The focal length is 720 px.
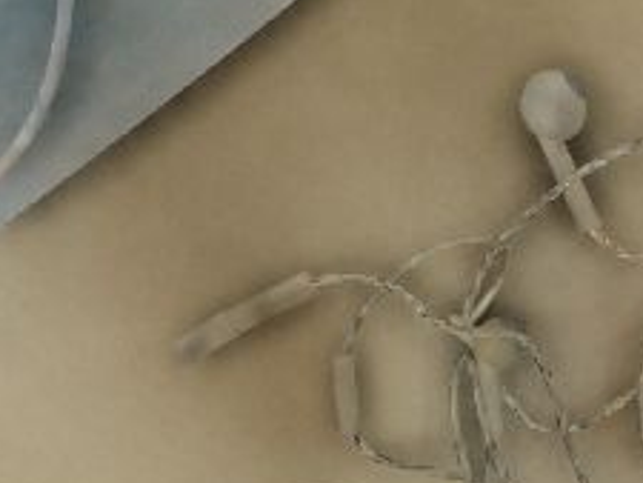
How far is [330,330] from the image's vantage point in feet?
0.604

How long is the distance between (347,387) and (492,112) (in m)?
0.075

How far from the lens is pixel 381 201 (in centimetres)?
17.6

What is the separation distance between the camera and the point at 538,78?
6.09 inches

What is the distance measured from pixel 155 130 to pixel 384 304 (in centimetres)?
7.0

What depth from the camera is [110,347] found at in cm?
19.7

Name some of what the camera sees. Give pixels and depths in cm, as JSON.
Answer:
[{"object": "wired earphones", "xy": [487, 370], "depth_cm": 16.9}]

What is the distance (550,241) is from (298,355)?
6.9cm

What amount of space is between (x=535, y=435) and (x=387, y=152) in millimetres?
80

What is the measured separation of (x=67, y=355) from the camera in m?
0.200

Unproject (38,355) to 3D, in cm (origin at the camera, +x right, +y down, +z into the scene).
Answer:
(-6.8, 2.8, 20.1)

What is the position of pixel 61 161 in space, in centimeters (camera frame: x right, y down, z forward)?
(-5.8, -1.9, 18.3)

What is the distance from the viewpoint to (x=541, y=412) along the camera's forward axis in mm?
175

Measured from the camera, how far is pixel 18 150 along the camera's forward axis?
7.12 inches

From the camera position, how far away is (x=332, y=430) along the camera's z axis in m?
0.188
